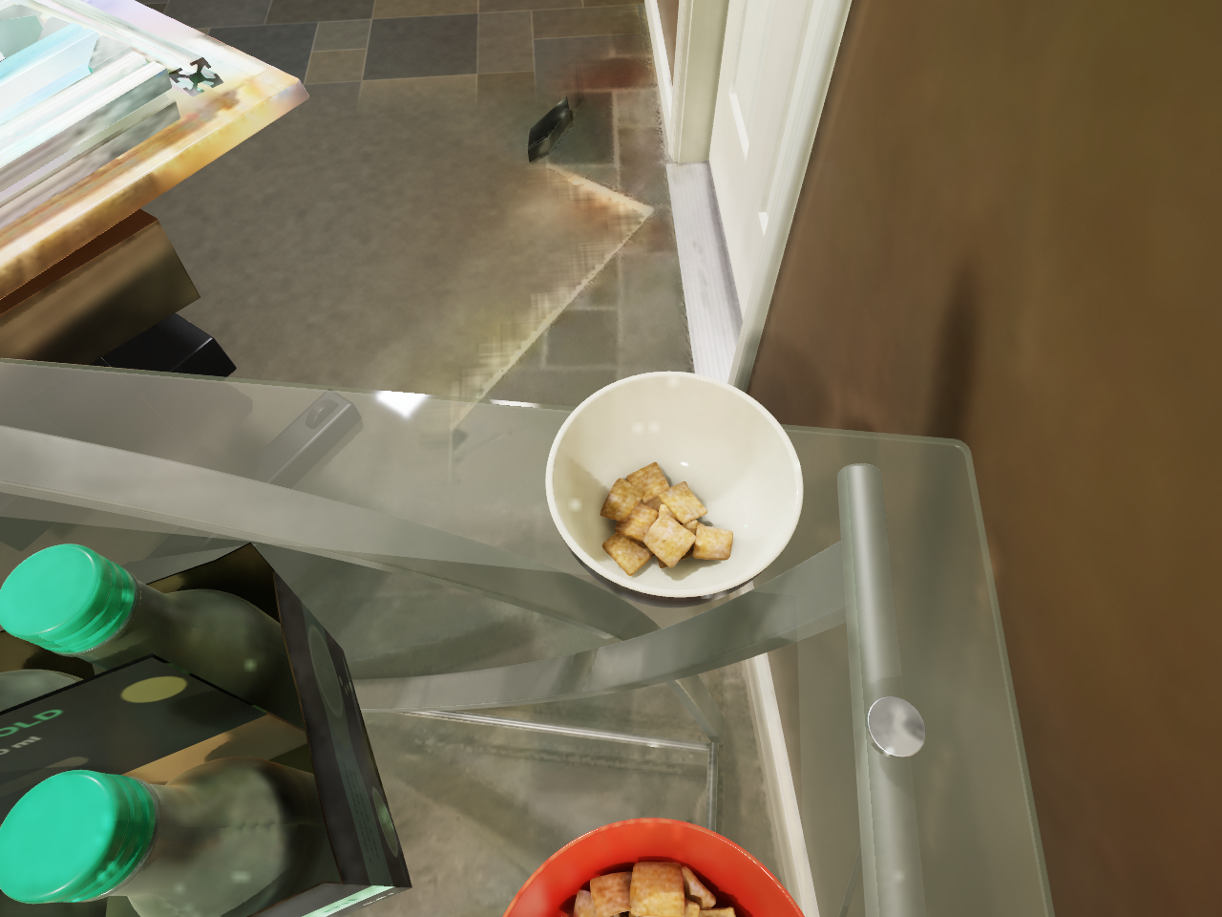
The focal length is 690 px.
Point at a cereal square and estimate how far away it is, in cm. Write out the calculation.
Pixel: (654, 879)
Opposite edges: (630, 889), (683, 889)
Apparent span = 683 - 630 = 53 px
Real span ≈ 2.0 cm
Distance = focal length · real span / apparent span = 690 · 2.0 / 53 = 26.0 cm
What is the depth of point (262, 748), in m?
0.236
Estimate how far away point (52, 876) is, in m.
0.142
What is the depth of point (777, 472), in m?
0.324
